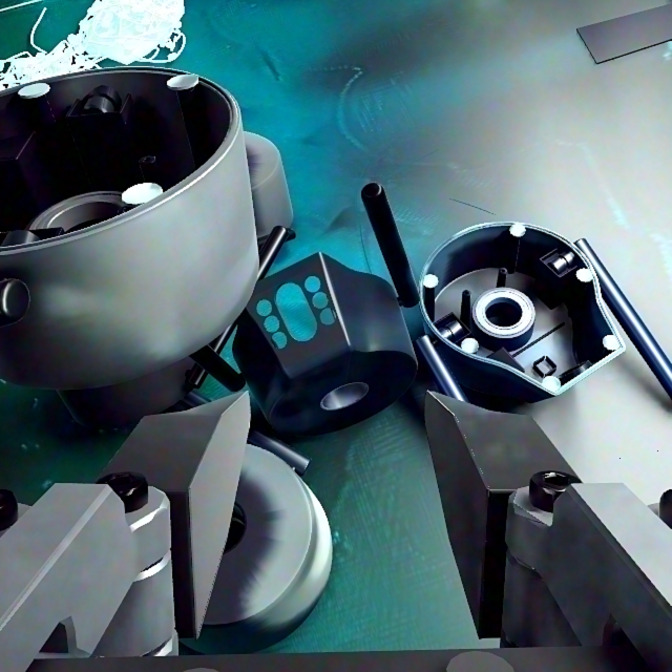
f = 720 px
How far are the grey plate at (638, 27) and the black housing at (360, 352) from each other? 0.518 m
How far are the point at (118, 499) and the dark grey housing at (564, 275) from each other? 0.483 m
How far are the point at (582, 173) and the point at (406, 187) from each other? 0.152 m
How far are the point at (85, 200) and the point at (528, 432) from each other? 0.215 m
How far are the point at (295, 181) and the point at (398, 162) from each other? 0.096 m
